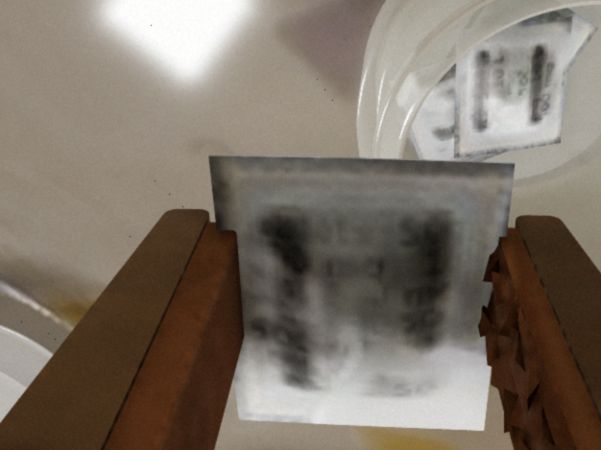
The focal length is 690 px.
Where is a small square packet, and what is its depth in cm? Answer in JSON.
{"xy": [390, 277], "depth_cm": 6.3}
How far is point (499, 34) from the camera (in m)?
0.153
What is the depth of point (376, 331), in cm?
6.5
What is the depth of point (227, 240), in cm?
6.2
